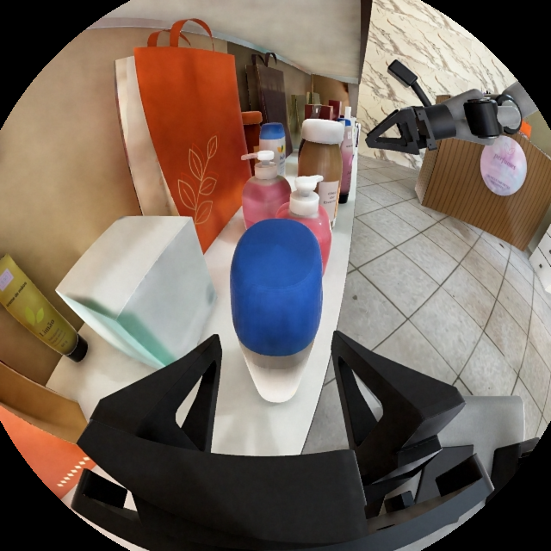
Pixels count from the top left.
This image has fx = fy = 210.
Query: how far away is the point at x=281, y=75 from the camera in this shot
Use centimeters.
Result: 42.9
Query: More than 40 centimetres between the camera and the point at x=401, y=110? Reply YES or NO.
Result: NO
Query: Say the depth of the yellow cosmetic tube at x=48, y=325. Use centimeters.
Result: 12.2
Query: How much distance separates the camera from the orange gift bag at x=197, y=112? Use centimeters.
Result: 20.2
